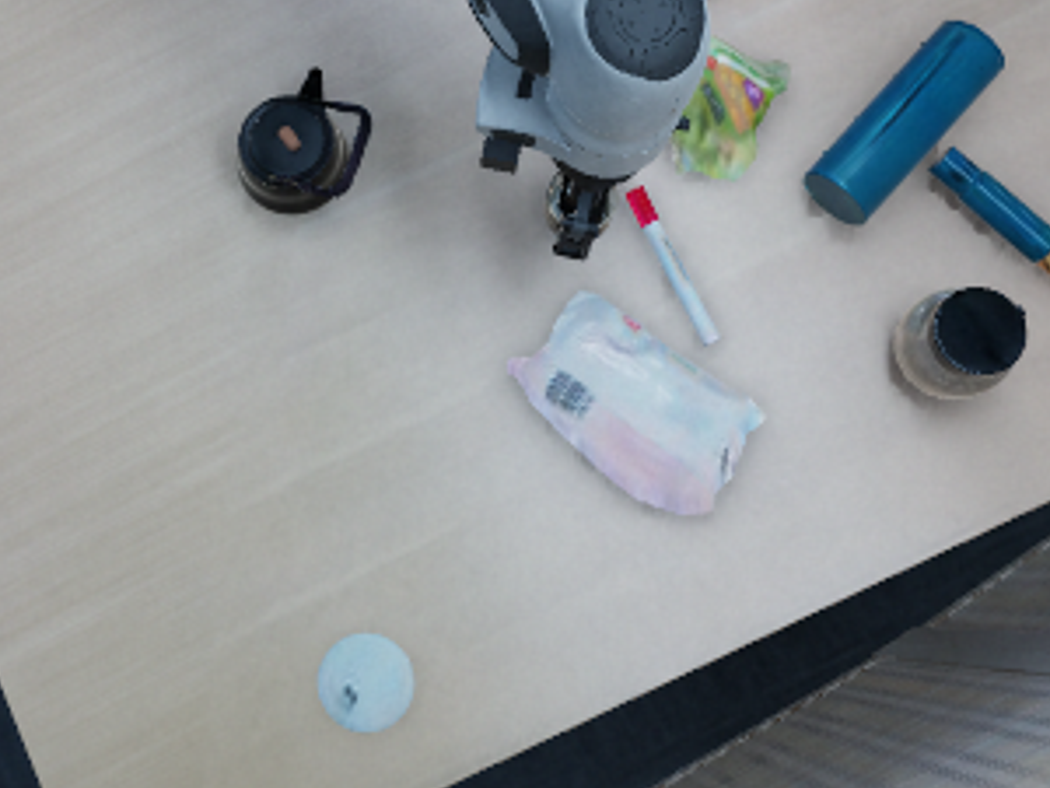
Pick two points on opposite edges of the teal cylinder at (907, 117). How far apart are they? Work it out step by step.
Physical size ≈ 18.6 cm
Edge pixels: (825, 209), (985, 32)
Size in the image = sqrt((985 - 825)^2 + (209 - 32)^2) = 239 px
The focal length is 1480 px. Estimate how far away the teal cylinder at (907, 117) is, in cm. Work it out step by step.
Distance = focal length * physical size / size in the image = 1480 * 18.6 / 239 = 115.2 cm
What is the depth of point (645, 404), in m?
1.19
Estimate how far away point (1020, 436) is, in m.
1.18
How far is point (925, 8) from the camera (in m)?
1.25
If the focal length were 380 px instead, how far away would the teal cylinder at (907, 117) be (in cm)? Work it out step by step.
Distance = focal length * physical size / size in the image = 380 * 18.6 / 239 = 29.6 cm
